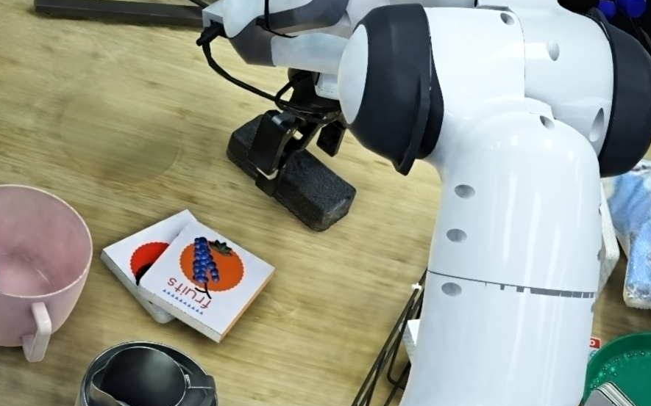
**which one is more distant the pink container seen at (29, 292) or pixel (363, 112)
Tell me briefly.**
Farther: the pink container seen at (29, 292)

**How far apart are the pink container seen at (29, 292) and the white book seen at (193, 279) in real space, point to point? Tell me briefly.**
My estimate is 0.15m.

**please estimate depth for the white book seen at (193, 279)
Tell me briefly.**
I'd say 2.15m.

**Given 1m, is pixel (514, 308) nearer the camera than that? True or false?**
false

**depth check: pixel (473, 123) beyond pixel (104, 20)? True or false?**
false

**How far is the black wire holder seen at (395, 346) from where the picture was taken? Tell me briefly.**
Close to 2.13m.

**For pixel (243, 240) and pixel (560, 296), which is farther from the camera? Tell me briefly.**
Pixel (243, 240) is further away.

